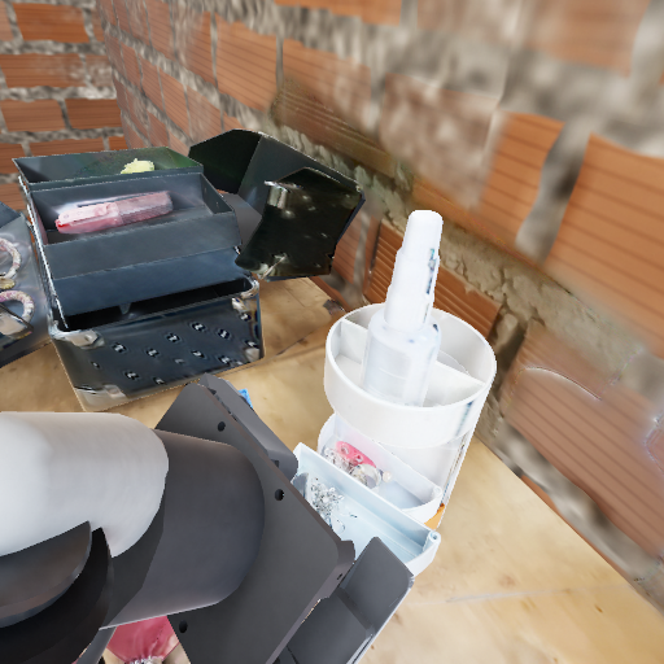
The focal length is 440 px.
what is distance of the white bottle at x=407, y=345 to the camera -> approximately 21.4 cm
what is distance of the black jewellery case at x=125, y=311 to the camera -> approximately 52.2 cm
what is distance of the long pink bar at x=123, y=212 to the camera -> approximately 40.8 cm
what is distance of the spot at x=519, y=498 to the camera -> approximately 35.6 cm
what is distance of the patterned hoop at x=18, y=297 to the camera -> approximately 37.3 cm
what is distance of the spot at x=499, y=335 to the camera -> approximately 36.0 cm
